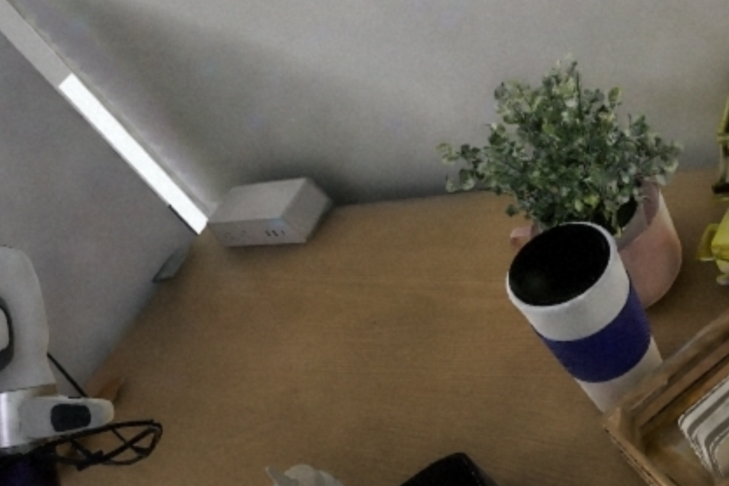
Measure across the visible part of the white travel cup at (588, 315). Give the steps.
True span ~ 8.1 cm
Edge pixels: (549, 348), (631, 281)
Span in pixels = sqrt((631 - 549)**2 + (348 - 281)**2) = 106 px
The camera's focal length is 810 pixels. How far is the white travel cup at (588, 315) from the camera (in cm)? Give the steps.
Depth = focal length * true span / span in pixels = 810 * 8.1 / 106 = 61.9 cm
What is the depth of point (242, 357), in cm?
101.6
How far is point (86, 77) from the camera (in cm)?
122.0
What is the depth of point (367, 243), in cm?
105.7
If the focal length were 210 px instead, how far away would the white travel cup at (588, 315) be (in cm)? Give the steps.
Depth = focal length * true span / span in pixels = 210 * 8.1 / 106 = 16.0 cm
